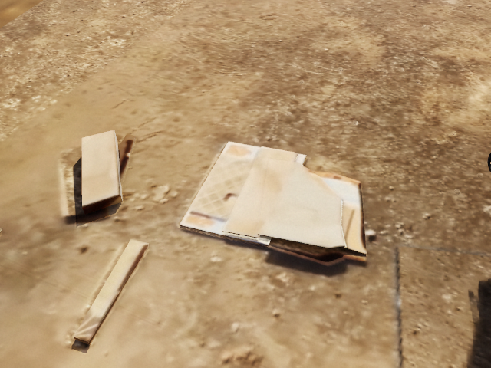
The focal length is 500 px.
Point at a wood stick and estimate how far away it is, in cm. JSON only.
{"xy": [115, 287], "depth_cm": 105.9}
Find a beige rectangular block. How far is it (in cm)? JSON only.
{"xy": [107, 168], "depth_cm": 128.8}
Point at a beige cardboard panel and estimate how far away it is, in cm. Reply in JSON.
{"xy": [251, 189], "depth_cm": 124.8}
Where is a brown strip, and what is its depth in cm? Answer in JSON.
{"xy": [125, 153], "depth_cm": 135.9}
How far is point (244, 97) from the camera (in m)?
1.531
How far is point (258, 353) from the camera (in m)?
0.955
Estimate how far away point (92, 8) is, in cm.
199.1
